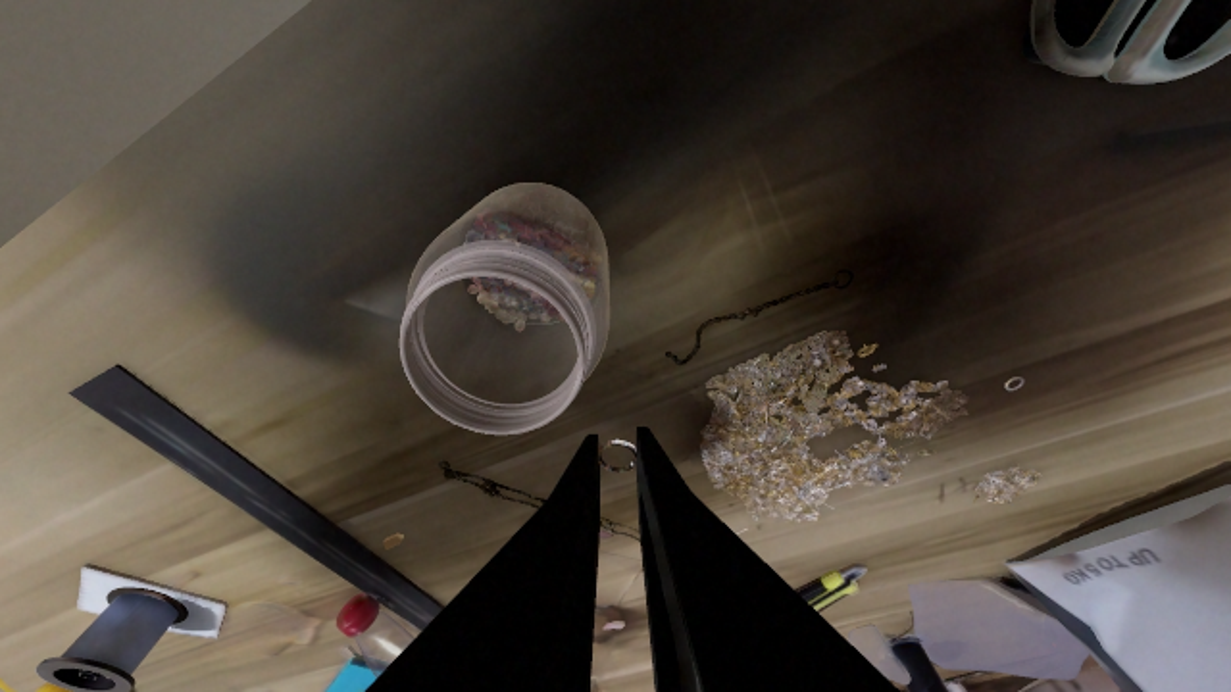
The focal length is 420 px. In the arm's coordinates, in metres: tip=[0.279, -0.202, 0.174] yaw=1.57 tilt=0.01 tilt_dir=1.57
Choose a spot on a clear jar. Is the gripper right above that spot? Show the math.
Clear jar: pixel (514, 381)
Where the gripper would land: (612, 260)
Gap right in the image ≈ -0.049 m
Gap up in the image ≈ -0.035 m
Image right, in the arm's axes = (cos(yaw), sin(yaw)) = (cos(1.57), sin(1.57)) = (0.001, 1.000)
Image up, in the arm's axes = (-sin(yaw), cos(yaw)) = (-1.000, 0.001)
Move = gap right × image right + gap up × image up = -0.049 × (0.001, 1.000) + (-0.035) × (-1.000, 0.001) = (0.035, -0.049) m
Goal = tip + move = (0.279, -0.202) + (0.035, -0.049) = (0.314, -0.251) m
Distance to move = √(0.035² + (-0.049)²) = 0.060 m
Lined up (within 0.02 m)? 0.060 ≥ 0.02, so no
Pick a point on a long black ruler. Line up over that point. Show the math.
Long black ruler: pixel (210, 454)
Where the gripper would land: (612, 260)
Gap right in the image ≈ -0.303 m
Gap up in the image ≈ -0.140 m
Image right, in the arm's axes = (cos(yaw), sin(yaw)) = (cos(1.57), sin(1.57)) = (0.001, 1.000)
Image up, in the arm's axes = (-sin(yaw), cos(yaw)) = (-1.000, 0.001)
Move = gap right × image right + gap up × image up = -0.303 × (0.001, 1.000) + (-0.140) × (-1.000, 0.001) = (0.140, -0.303) m
Goal = tip + move = (0.279, -0.202) + (0.140, -0.303) = (0.419, -0.505) m
Distance to move = √(0.140² + (-0.303)²) = 0.334 m
Lined up already (within 0.02 m)? 0.334 ≥ 0.02, so no
